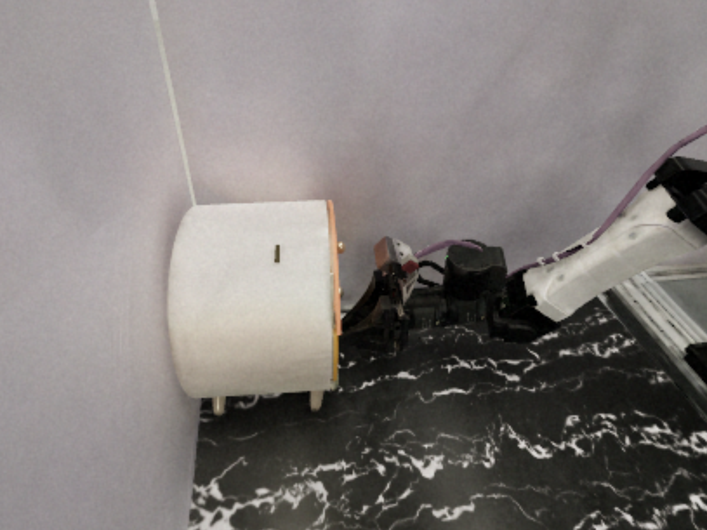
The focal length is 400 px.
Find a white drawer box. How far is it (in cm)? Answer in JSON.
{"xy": [264, 329], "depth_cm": 42.1}
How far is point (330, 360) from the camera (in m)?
0.444
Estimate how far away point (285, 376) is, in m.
0.453
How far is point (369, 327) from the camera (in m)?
0.533
